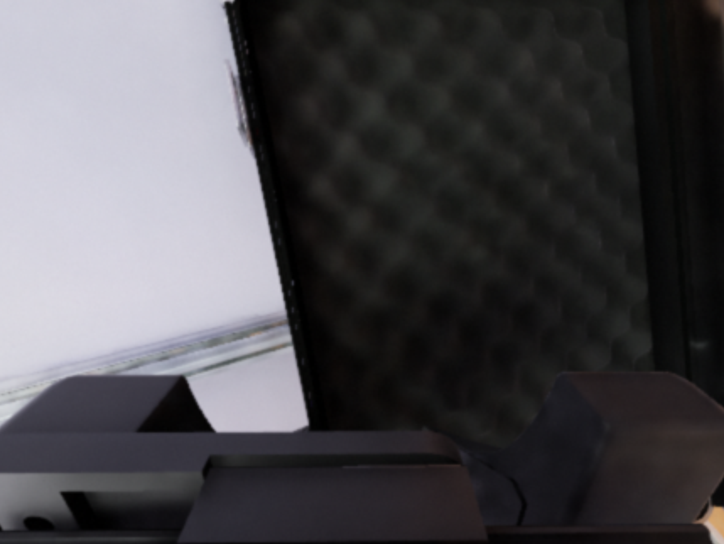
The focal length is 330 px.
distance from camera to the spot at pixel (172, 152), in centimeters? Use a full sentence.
The depth of the spot at pixel (172, 152) is 17.9cm.

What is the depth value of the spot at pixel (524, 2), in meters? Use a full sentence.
Measured from the camera, the spot at pixel (524, 2) is 0.158m away.

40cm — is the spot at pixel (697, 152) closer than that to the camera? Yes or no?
yes

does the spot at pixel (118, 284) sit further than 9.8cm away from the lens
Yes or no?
yes

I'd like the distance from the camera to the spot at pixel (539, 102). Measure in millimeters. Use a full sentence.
Along the camera's viewing axis, the spot at pixel (539, 102) is 163mm out.

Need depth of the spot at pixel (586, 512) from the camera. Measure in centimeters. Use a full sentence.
The spot at pixel (586, 512) is at a depth of 4.9cm.

